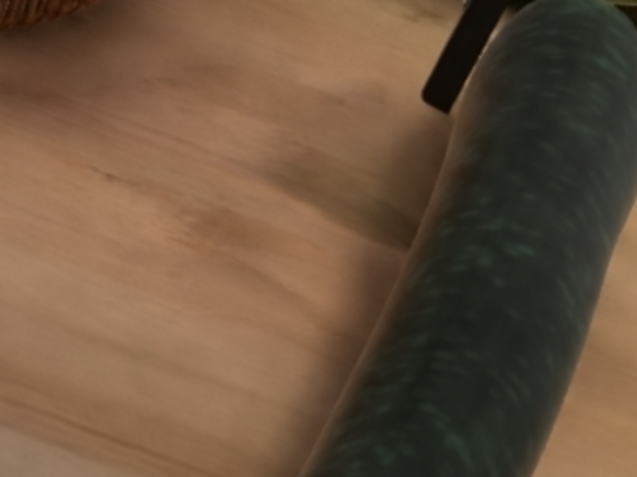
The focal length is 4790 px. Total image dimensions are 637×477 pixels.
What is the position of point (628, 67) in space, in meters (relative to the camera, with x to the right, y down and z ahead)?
(0.065, -0.036, 0.995)

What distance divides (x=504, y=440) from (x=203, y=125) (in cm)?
17.6

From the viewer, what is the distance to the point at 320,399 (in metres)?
0.906

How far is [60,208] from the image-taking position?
941 millimetres

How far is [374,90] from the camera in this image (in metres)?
1.045

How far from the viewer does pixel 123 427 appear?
87.0cm

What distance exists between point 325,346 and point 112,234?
4.8cm

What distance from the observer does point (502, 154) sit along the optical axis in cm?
93.6

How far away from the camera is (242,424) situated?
34.90 inches

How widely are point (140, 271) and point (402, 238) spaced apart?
0.075 meters

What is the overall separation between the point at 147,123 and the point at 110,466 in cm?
14.9

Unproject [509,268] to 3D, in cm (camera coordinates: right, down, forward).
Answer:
(3.6, 0.6, 88.8)

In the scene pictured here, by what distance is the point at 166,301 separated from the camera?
0.921 m

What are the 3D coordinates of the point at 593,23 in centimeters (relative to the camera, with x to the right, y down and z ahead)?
(5.8, -4.5, 100.5)

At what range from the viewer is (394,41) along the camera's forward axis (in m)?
1.073

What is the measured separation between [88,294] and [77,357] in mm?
27

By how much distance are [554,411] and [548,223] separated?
0.051 m

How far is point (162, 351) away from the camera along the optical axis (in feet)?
2.958
